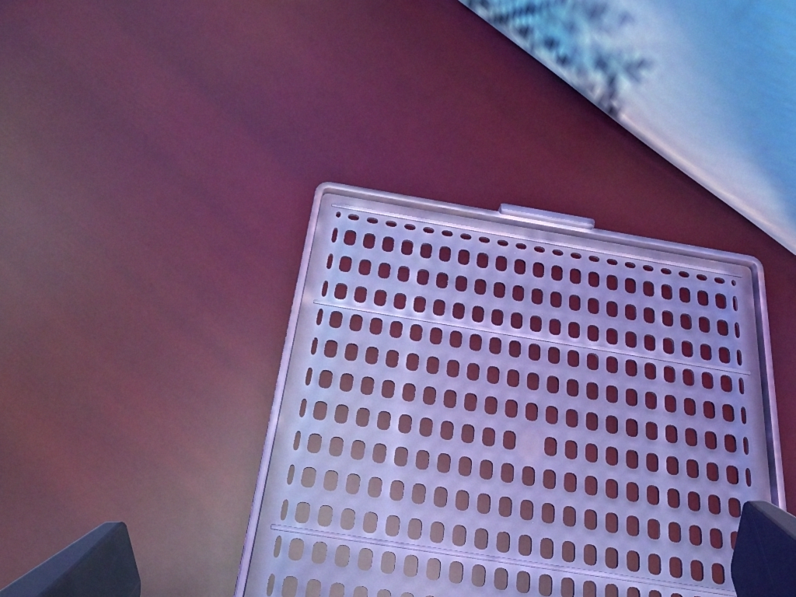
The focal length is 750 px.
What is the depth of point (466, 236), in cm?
24.1
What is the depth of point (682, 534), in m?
0.21
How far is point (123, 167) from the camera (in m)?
0.24
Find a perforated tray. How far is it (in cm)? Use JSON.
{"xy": [510, 227], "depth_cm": 24.3}
